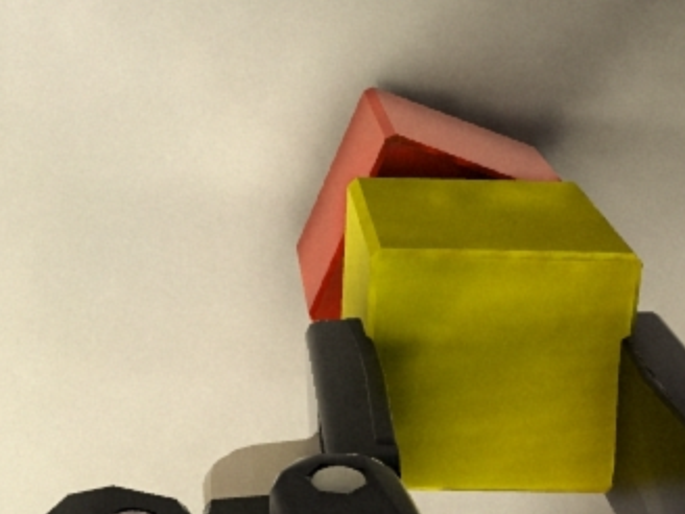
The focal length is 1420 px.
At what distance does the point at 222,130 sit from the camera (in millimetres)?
216

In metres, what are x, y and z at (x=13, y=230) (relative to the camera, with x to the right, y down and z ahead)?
(-0.051, -0.004, 0.218)

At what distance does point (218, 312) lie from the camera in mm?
226

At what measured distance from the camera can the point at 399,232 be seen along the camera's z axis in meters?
0.16

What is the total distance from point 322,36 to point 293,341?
50mm

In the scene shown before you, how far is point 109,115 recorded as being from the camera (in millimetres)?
213

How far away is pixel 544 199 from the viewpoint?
0.578ft

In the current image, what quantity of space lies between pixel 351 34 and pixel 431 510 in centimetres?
8.3

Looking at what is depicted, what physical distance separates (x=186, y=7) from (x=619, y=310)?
84 millimetres

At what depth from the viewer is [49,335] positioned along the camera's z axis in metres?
0.23

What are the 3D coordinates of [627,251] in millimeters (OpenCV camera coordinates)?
(31, -1, 160)

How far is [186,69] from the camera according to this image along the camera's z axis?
0.695 feet

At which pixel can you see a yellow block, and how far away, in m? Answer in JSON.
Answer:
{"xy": [477, 383], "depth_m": 0.163}

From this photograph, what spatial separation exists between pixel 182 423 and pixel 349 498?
0.371 feet

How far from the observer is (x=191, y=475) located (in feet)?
0.77
